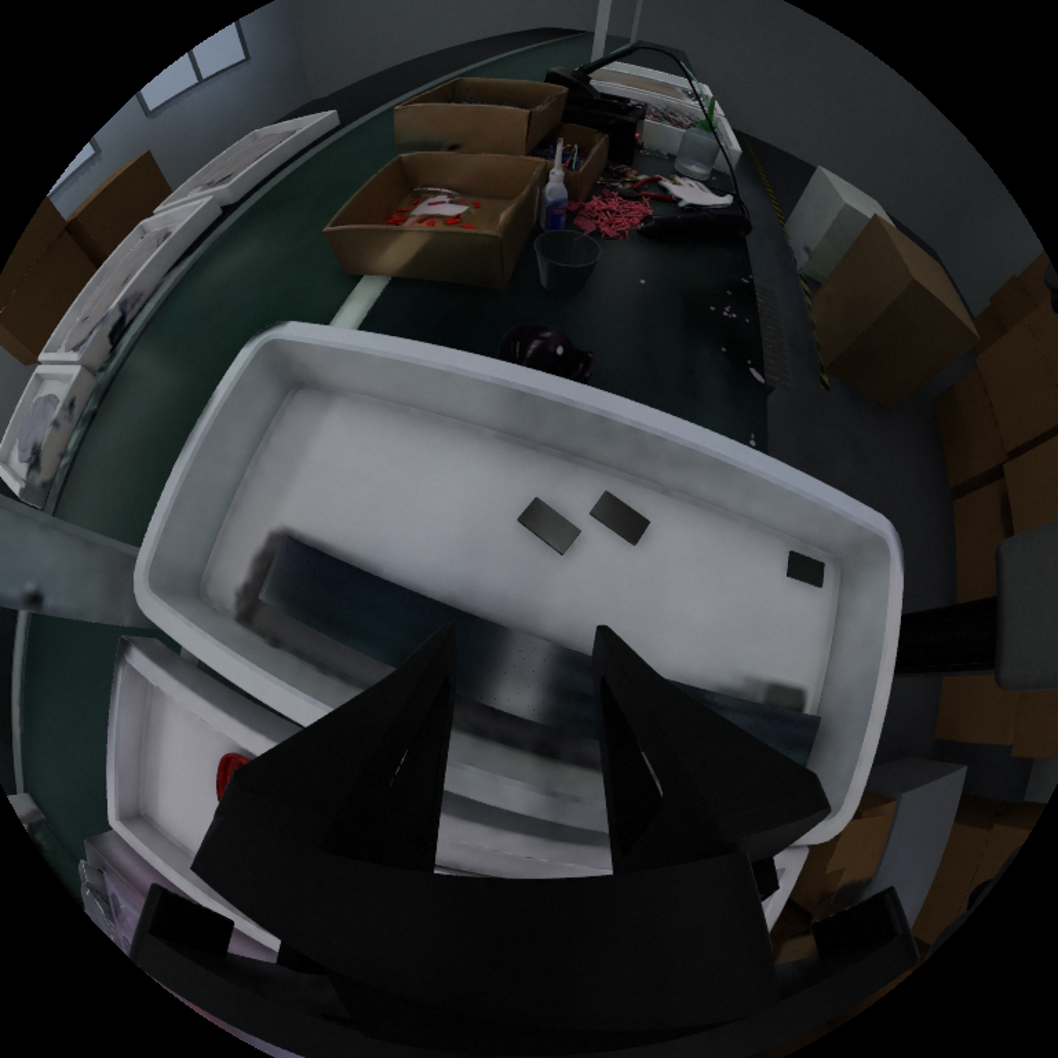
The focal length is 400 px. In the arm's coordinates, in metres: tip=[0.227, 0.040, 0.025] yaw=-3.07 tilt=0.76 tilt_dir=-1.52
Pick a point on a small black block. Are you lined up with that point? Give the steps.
Small black block: at (610, 511)
Where the gripper would land if lowered vertically: (521, 639)
Offset right in the picture ≈ 0.044 m
Offset up in the picture ≈ 0.062 m
Picture right, in the arm's axes = (cos(yaw), sin(yaw)) = (cos(-3.07), sin(-3.07)) = (-0.997, -0.072)
Picture up, in the arm's axes = (-sin(yaw), cos(yaw)) = (0.072, -0.997)
Move = offset right × picture right + offset up × picture up = 0.044 × (-0.997, -0.072) + 0.062 × (0.072, -0.997) = (-0.039, -0.065) m
Target = tip + move = (0.227, 0.040) + (-0.039, -0.065) = (0.188, -0.025) m
Length of the move = √((-0.039)² + (-0.065)²) = 0.076 m
Lined up (within 0.02 m)? 0.076 ≥ 0.02, so no
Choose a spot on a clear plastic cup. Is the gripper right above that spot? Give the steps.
Clear plastic cup: at (558, 265)
Where the gripper would land if lowered vertically: (521, 639)
Offset right in the picture ≈ 0.028 m
Offset up in the picture ≈ 0.313 m
Picture right, in the arm's axes = (cos(yaw), sin(yaw)) = (cos(-3.07), sin(-3.07)) = (-0.997, -0.072)
Picture up, in the arm's axes = (-sin(yaw), cos(yaw)) = (0.072, -0.997)
Move = offset right × picture right + offset up × picture up = 0.028 × (-0.997, -0.072) + 0.313 × (0.072, -0.997) = (-0.005, -0.314) m
Target = tip + move = (0.227, 0.040) + (-0.005, -0.314) = (0.222, -0.274) m
Length of the move = √((-0.005)² + (-0.314)²) = 0.314 m
Lined up (within 0.02 m)? 0.314 ≥ 0.02, so no
